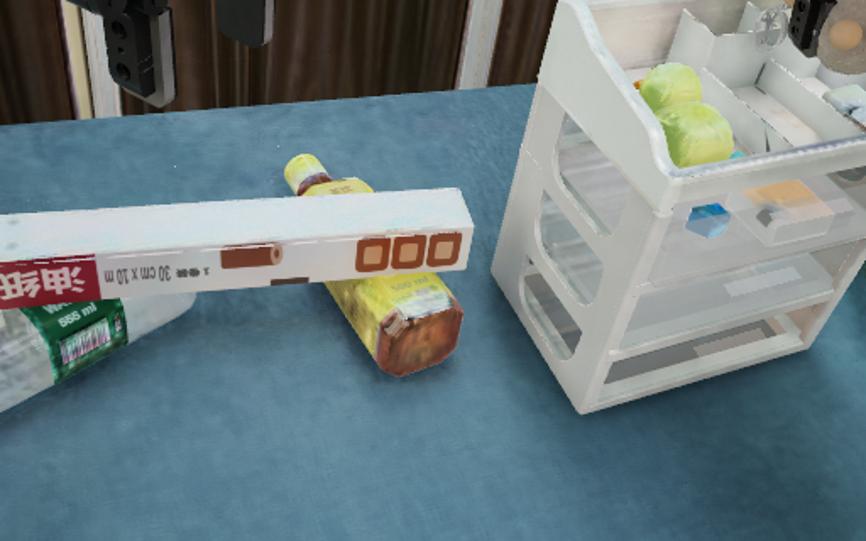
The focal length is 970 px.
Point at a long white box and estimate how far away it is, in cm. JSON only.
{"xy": [120, 269], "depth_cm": 61.4}
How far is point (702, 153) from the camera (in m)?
0.550
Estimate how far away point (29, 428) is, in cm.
62.0
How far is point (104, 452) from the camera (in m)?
0.615
